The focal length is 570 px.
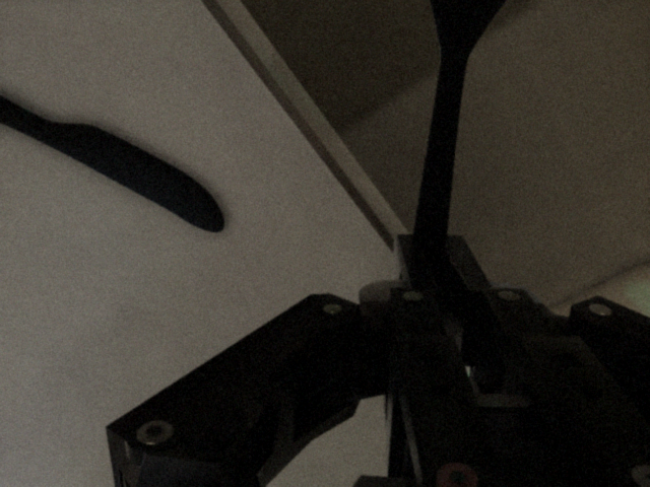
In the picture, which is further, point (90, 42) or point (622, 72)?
point (622, 72)

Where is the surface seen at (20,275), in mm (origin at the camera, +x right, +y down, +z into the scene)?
(-117, 12, 221)

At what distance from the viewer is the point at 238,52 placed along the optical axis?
0.179 meters

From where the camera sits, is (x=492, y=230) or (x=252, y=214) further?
(x=492, y=230)

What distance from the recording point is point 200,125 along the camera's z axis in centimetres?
19.1

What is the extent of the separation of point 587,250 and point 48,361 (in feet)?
1.141

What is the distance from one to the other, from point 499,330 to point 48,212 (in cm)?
16.5

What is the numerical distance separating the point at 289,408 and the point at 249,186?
107 millimetres

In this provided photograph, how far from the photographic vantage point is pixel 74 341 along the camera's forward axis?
0.784 feet

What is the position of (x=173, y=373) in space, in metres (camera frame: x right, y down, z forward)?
(-0.066, 0.057, 0.250)

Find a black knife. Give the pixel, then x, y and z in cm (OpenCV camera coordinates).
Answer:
(153,175), at (-5.9, -2.4, 19.8)

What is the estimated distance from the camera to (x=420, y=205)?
0.160 meters

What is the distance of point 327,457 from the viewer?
28.0 cm

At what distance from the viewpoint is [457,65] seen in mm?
140

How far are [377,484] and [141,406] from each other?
1.60 inches

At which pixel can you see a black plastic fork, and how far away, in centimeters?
(465, 27), 13.3 centimeters

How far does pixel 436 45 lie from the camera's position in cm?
33.2

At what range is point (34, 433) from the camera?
26.8cm

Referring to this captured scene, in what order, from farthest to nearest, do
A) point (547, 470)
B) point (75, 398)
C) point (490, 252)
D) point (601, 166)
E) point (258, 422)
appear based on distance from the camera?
point (490, 252) > point (601, 166) > point (75, 398) > point (258, 422) > point (547, 470)
